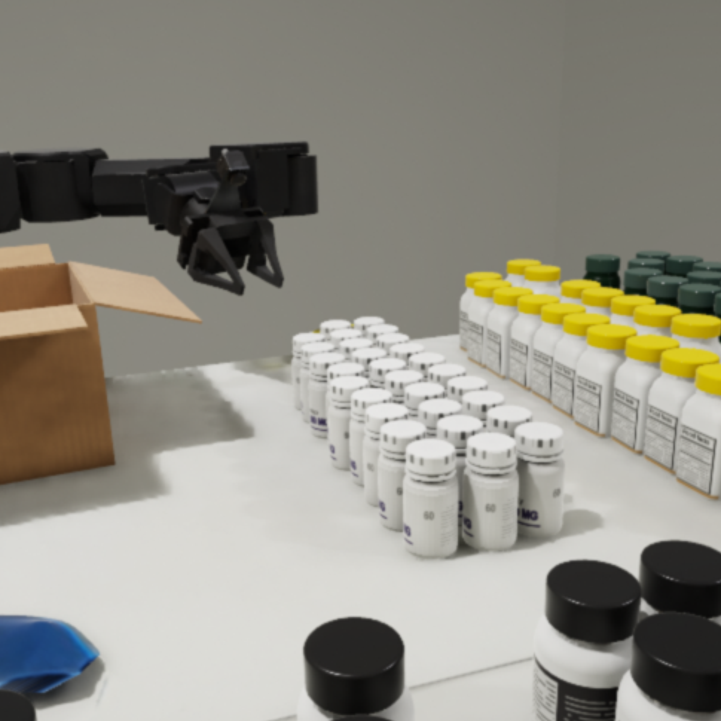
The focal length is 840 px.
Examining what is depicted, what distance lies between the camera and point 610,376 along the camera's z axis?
0.781 m

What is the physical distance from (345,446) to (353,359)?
0.368 ft

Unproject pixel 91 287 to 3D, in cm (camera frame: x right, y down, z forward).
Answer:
(-25.5, -6.9, 79.1)

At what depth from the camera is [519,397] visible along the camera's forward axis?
3.015 feet

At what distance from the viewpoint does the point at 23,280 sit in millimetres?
913

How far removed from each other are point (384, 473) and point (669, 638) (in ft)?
1.002

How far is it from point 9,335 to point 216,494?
210 millimetres

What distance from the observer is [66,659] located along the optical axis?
0.465 meters

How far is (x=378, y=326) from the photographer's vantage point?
0.917m

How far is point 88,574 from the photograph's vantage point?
583mm

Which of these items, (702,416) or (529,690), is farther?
(702,416)

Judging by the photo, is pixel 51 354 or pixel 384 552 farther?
pixel 51 354

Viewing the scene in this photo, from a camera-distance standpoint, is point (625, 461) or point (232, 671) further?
point (625, 461)

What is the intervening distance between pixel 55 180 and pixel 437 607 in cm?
98.4

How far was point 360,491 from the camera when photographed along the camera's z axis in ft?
2.308

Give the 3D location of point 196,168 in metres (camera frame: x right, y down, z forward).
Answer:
(-0.211, -0.247, 1.084)

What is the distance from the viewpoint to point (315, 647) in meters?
0.335
